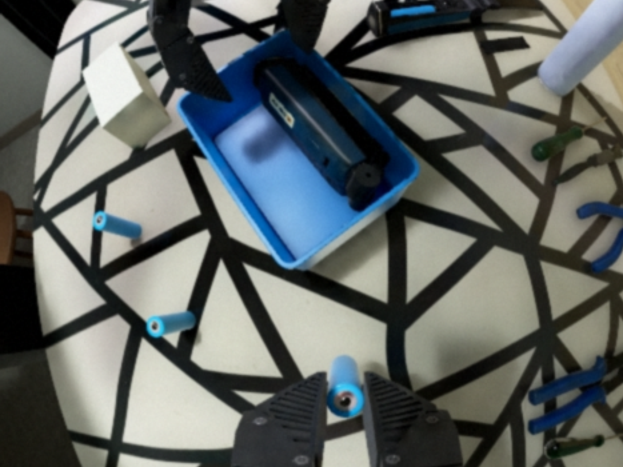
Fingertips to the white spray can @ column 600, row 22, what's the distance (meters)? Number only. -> 0.398
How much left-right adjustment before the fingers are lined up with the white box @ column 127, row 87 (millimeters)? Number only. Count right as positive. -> -226
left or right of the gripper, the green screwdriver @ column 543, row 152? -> right
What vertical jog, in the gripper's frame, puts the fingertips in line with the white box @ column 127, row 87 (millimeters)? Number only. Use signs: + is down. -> -235
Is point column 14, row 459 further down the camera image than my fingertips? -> yes
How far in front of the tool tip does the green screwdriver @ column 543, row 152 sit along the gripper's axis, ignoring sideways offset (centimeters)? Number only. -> 16.1
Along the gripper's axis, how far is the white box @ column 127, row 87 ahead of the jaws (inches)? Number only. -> 4.8
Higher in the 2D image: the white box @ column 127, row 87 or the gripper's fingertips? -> the white box @ column 127, row 87
